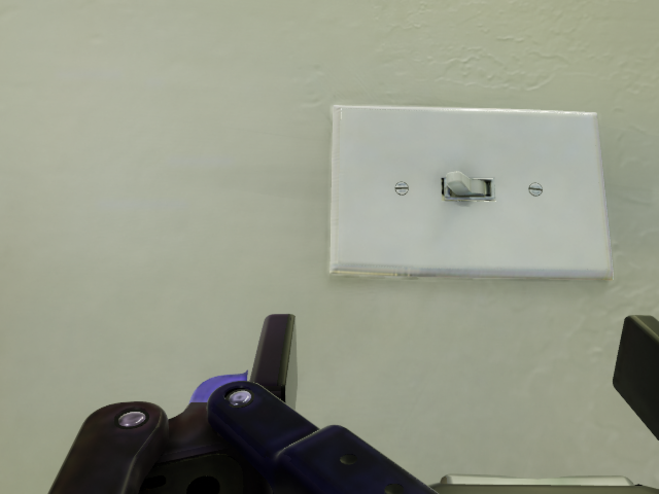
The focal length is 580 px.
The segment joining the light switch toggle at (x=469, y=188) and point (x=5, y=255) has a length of 0.204 m.
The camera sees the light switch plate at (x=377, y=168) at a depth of 0.262 m.
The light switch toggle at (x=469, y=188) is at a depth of 0.259 m.
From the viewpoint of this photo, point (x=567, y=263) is 0.253 m away.
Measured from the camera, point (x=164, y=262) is 0.252 m away.
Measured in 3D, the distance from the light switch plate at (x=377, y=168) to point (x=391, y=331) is 0.073 m.
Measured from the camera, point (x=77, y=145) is 0.264 m away.
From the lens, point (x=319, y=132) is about 0.270 m away.
